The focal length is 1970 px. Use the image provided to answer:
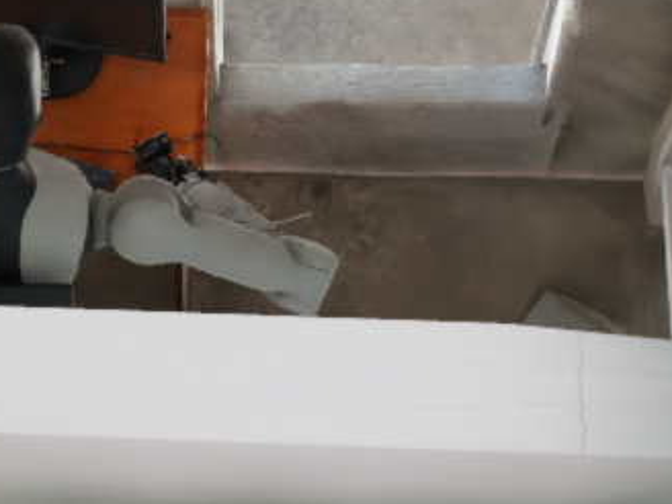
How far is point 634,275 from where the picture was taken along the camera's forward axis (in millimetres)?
4622

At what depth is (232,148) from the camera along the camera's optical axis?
4.569m

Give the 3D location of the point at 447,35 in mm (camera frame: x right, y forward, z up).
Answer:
(277, 4885, 537)

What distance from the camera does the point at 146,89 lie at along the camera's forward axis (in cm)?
391.1

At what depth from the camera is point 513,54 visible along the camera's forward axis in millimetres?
4875

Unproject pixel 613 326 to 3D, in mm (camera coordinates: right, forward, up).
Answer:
(636, 4532, -171)

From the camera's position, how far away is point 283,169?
15.294ft

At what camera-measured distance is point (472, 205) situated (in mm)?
4671

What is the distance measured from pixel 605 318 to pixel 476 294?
0.989 feet

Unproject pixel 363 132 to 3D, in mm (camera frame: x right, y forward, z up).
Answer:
(63, 4492, 273)

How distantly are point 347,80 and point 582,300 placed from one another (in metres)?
0.766

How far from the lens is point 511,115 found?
4436 millimetres

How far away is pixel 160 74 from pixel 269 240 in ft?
2.501

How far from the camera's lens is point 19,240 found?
121.32 inches

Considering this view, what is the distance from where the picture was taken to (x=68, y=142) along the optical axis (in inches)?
151.67

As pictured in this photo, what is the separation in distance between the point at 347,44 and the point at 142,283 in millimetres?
816
